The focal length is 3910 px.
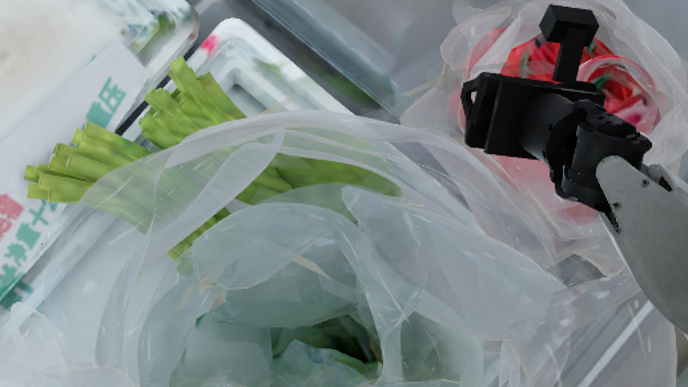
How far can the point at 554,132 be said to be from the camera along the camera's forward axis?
3334mm

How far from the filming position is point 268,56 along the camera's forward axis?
368.7 centimetres

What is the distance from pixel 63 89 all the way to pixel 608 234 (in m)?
0.603

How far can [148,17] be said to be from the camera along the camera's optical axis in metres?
3.702

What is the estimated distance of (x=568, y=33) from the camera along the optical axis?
11.055 feet

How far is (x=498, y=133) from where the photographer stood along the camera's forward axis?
3.388m

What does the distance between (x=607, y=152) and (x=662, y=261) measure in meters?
0.103

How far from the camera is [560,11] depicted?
11.078ft

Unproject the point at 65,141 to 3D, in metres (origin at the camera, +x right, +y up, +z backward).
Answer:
(-0.261, 0.049, -3.660)

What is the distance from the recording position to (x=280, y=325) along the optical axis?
11.488ft

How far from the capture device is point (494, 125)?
3.385 meters

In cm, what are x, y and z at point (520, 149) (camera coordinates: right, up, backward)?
(15.4, 3.8, -340.2)

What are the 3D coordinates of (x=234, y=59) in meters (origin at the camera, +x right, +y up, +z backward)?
(-0.103, 0.127, -3.690)

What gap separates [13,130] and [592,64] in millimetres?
559

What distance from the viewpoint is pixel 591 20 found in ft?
11.099
